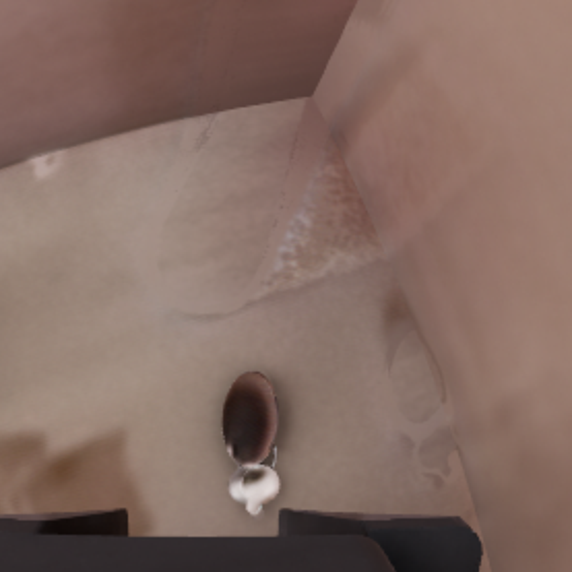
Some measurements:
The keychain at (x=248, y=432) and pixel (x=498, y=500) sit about 15.0 centimetres from each other.
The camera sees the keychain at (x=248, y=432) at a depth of 30.1 centimetres.
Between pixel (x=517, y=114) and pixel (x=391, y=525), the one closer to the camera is pixel (x=391, y=525).
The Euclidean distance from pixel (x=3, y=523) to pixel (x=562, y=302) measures 23.3 centimetres.
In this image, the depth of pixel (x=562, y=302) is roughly 23.9 centimetres.
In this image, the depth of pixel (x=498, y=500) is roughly 30.8 centimetres.
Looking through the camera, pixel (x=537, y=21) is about 20.9 centimetres away.
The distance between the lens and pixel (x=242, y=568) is 7.0 centimetres.
